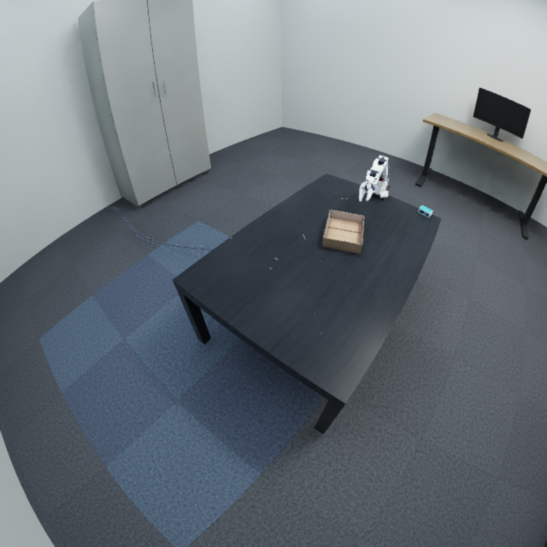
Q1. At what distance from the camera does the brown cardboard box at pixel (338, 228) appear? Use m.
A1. 1.23

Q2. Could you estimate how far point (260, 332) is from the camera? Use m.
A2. 0.87

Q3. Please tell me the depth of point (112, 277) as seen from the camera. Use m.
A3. 1.68

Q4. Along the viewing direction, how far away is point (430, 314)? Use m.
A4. 1.42

